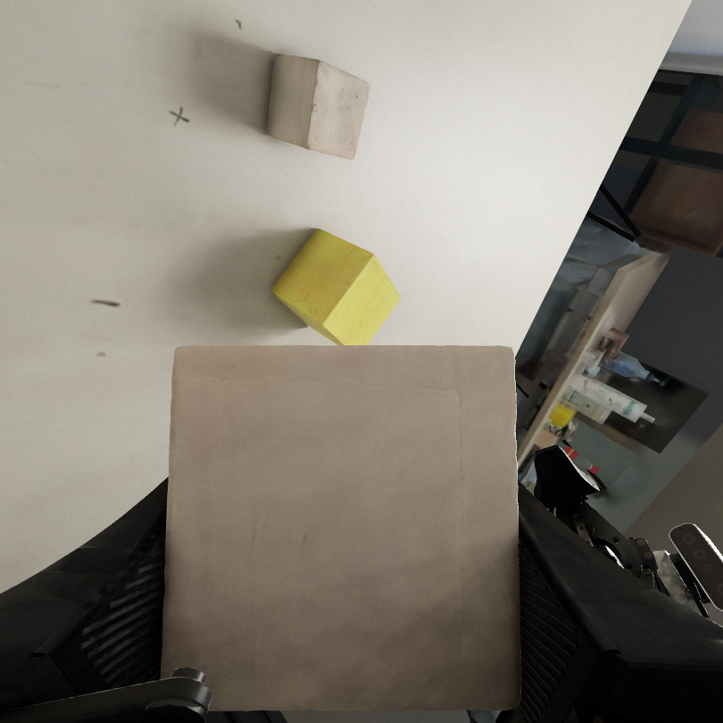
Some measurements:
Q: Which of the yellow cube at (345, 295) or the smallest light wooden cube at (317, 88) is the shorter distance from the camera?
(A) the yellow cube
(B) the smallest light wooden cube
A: (B)
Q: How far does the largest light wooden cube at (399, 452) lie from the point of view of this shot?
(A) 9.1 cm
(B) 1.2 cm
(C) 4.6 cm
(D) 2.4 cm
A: (A)
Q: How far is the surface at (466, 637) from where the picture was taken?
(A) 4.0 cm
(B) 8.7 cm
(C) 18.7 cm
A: (B)
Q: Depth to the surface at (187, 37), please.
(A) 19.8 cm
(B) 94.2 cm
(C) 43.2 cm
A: (A)
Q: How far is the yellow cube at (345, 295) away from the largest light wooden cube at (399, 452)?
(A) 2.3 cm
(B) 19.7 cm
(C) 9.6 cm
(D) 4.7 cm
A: (B)
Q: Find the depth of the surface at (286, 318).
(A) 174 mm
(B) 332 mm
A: (B)
